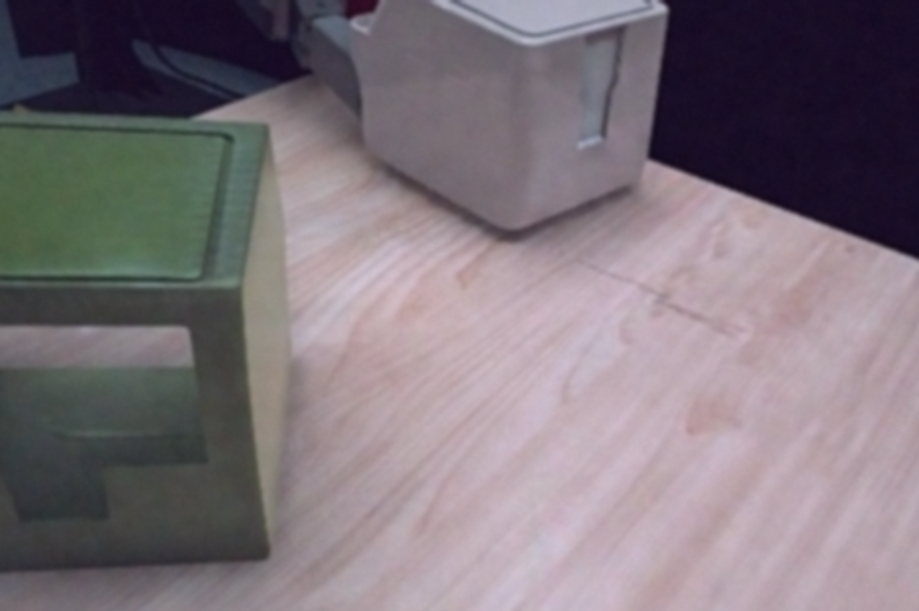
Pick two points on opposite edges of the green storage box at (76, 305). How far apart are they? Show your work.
Physical size ~ 17.3 cm
Edges: (76, 113), (76, 569)
Size in pixels = 569 - 113 = 456 px
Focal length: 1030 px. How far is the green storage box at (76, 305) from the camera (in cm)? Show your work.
Distance from the camera = focal length * physical size / size in pixels = 1030 * 17.3 / 456 = 39.1 cm
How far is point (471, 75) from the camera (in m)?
0.57
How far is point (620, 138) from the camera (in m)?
0.64
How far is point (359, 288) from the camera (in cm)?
55.8
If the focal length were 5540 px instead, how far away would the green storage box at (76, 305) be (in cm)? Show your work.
Distance from the camera = focal length * physical size / size in pixels = 5540 * 17.3 / 456 = 210.2 cm
